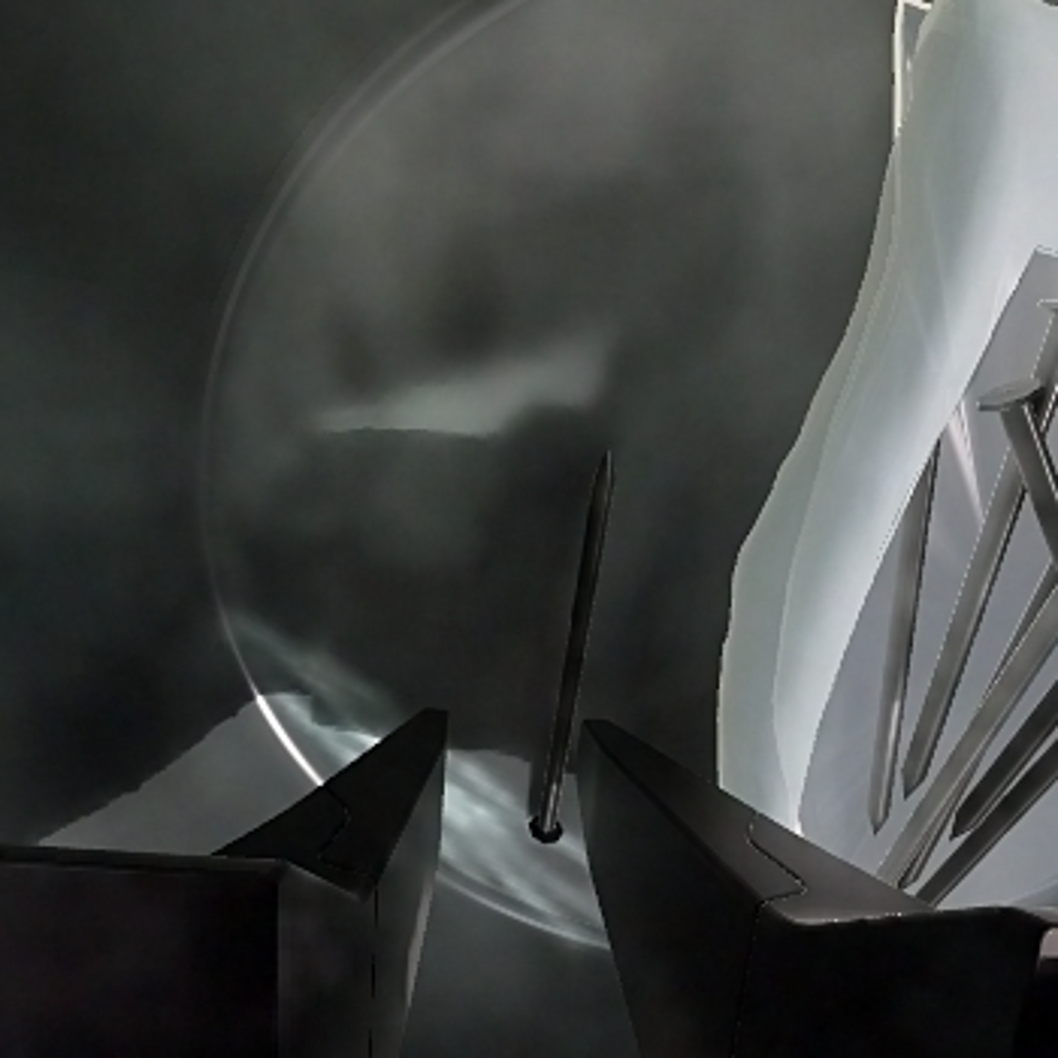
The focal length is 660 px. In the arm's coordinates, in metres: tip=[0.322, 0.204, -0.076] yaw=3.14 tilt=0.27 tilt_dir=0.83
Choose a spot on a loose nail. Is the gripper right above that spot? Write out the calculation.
Loose nail: pixel (566, 693)
Going straight down, the gripper lands at: (521, 697)
Offset right in the picture ≈ 0.008 m
Offset up in the picture ≈ 0.005 m
Picture right, in the arm's axes = (cos(yaw), sin(yaw)) = (cos(3.14), sin(3.14)) = (-1.000, 0.002)
Picture up, in the arm's axes = (-sin(yaw), cos(yaw)) = (-0.002, -1.000)
Move = offset right · picture right + offset up · picture up = 0.008 · (-1.000, 0.002) + 0.005 · (-0.002, -1.000) = (-0.008, -0.005) m
Goal = tip + move = (0.322, 0.204) + (-0.008, -0.005) = (0.314, 0.199) m
Distance to move = √((-0.008)² + (-0.005)²) = 0.009 m
Lined up (within 0.02 m)? 0.009 < 0.02, so yes
